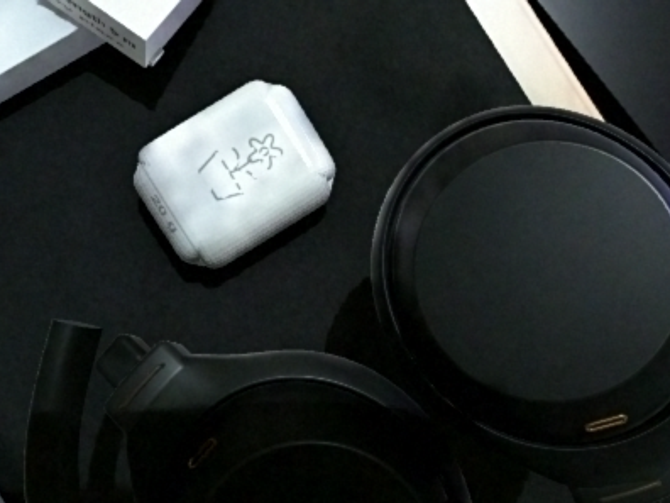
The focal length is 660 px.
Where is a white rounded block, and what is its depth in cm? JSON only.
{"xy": [214, 178], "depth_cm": 22.9}
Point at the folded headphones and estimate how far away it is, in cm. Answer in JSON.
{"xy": [574, 317], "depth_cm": 13.9}
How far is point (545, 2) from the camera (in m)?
0.285
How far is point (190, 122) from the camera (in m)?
0.230
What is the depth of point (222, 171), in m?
0.229
